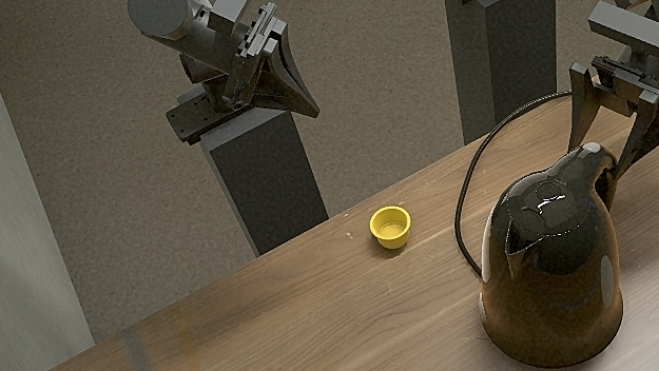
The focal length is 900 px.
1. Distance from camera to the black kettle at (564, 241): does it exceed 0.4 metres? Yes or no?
Yes.
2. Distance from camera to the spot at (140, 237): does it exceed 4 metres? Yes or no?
No.
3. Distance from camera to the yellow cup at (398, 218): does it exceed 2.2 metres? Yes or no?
No.
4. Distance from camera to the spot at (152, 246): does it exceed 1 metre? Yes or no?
Yes.
